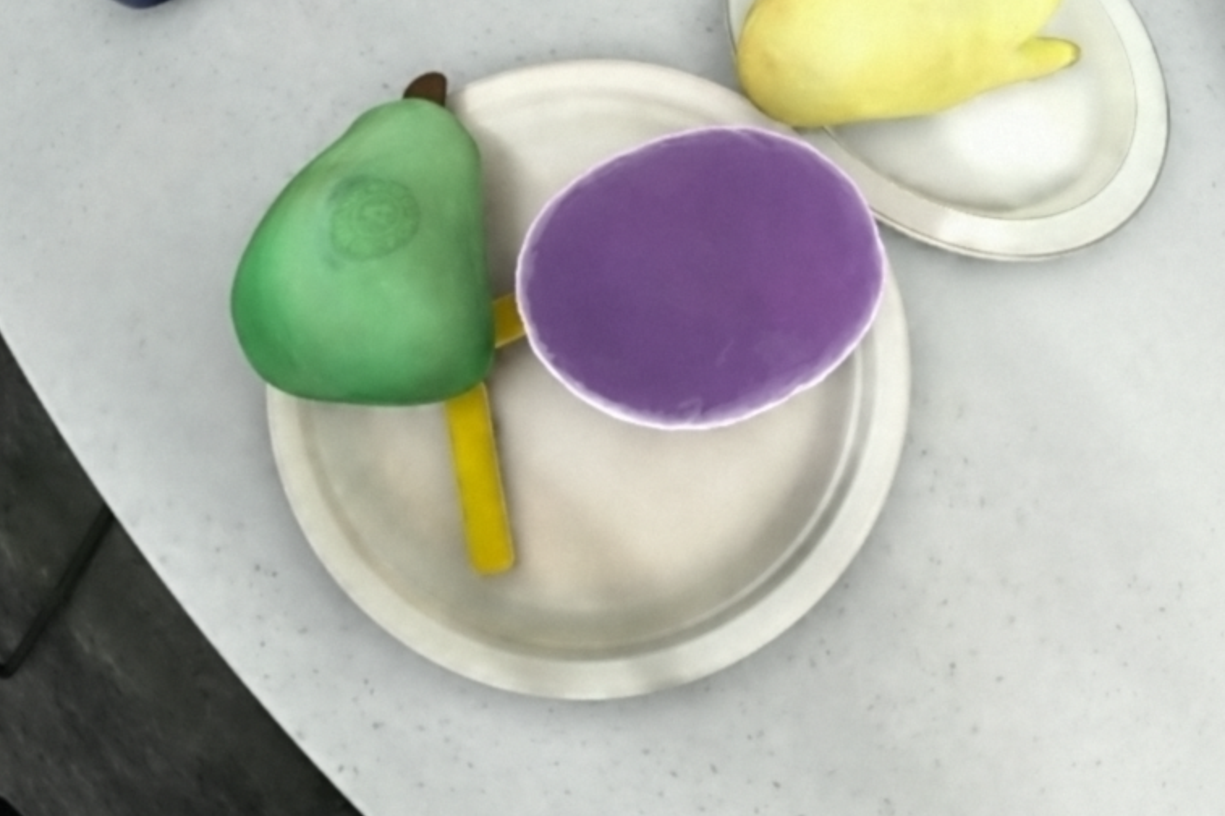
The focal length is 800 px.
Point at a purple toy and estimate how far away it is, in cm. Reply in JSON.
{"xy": [729, 248], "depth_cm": 15.9}
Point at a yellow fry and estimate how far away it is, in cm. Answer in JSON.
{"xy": [487, 523], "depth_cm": 20.9}
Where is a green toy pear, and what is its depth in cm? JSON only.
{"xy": [313, 282], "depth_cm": 14.9}
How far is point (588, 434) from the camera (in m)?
0.219
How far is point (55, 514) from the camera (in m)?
1.056
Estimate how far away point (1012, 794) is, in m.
0.229
